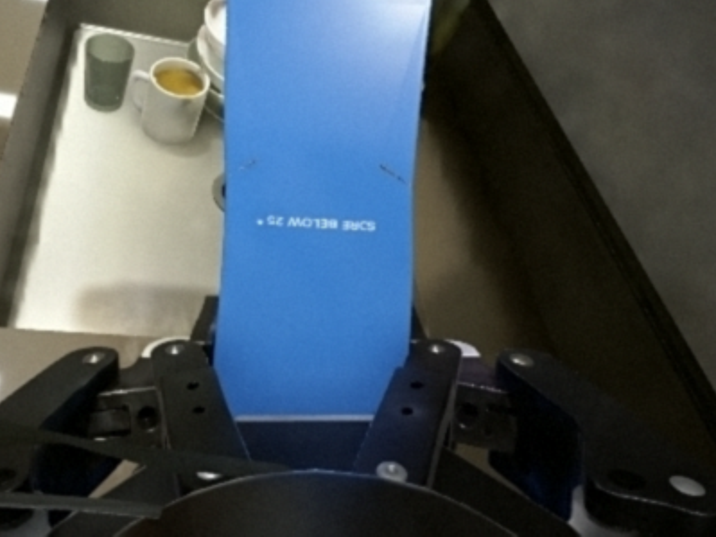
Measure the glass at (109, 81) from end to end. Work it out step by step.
Real size ~ 11.2 cm
Endpoints: (109, 34), (109, 111)
Size in the image = 111 - 34 = 77 px
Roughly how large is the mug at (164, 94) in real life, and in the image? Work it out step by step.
Real size ~ 12.5 cm
Endpoints: (150, 139), (177, 57)
Size in the image = sqrt((177 - 150)**2 + (139 - 57)**2) = 86 px
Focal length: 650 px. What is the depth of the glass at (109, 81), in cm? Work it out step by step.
Distance = focal length * real size / size in the image = 650 * 11.2 / 77 = 94.5 cm
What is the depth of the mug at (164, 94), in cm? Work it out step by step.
Distance = focal length * real size / size in the image = 650 * 12.5 / 86 = 94.5 cm
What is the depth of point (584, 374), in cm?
57.9
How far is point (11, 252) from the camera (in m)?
0.754
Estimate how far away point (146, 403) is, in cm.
15.0
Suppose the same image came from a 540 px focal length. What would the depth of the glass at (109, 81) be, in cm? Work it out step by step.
Distance = focal length * real size / size in the image = 540 * 11.2 / 77 = 78.5 cm
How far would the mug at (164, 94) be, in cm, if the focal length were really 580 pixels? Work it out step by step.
Distance = focal length * real size / size in the image = 580 * 12.5 / 86 = 84.3 cm
